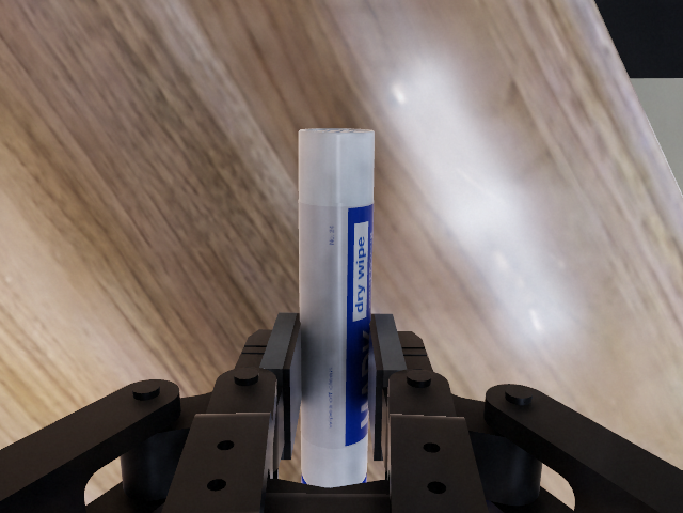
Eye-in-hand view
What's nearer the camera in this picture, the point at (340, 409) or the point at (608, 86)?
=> The point at (340, 409)
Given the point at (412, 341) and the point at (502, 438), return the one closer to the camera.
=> The point at (502, 438)
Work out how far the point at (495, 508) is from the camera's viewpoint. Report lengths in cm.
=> Around 10.9 centimeters
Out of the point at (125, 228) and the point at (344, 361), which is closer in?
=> The point at (344, 361)
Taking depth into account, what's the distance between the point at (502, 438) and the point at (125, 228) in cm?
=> Around 15.0 centimeters
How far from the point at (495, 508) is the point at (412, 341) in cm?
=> Around 4.7 centimeters
